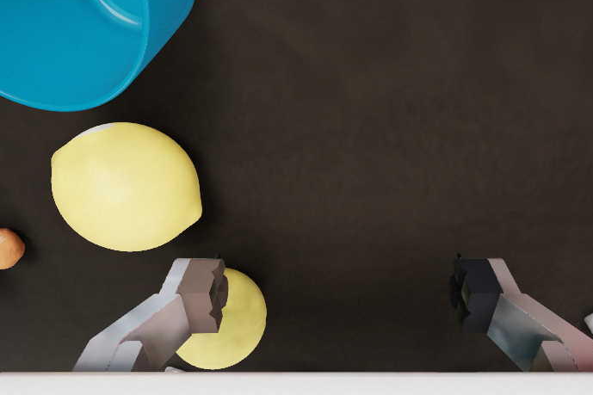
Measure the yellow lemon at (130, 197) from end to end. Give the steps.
Physical size ≈ 6.6 cm
Endpoints: (95, 126), (155, 246)
Size in the image = √((155 - 95)² + (246 - 126)²) = 134 px
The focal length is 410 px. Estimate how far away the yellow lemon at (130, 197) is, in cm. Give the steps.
Depth = focal length × physical size / size in the image = 410 × 6.6 / 134 = 20.2 cm
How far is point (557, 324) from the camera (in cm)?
10.6
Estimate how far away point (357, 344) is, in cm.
33.7
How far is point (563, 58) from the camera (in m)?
0.209
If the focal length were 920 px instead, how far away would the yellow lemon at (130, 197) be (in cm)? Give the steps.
Depth = focal length × physical size / size in the image = 920 × 6.6 / 134 = 45.3 cm
